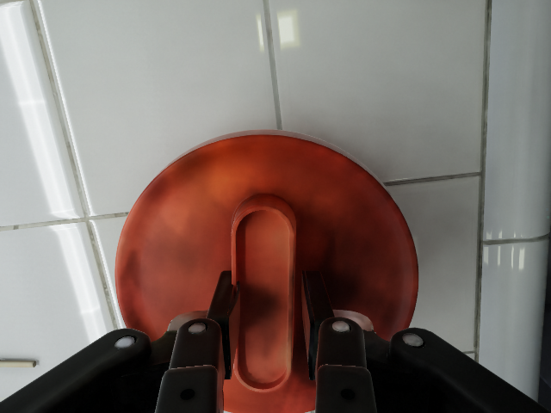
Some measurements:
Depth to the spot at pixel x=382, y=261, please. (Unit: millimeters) Close to 151 mm.
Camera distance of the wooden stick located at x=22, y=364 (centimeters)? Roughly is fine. 23 cm or so.
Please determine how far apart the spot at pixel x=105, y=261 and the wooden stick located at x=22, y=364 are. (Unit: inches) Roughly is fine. roughly 3 in
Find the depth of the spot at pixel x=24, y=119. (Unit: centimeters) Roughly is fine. Around 20 cm.
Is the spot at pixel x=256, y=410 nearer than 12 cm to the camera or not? no
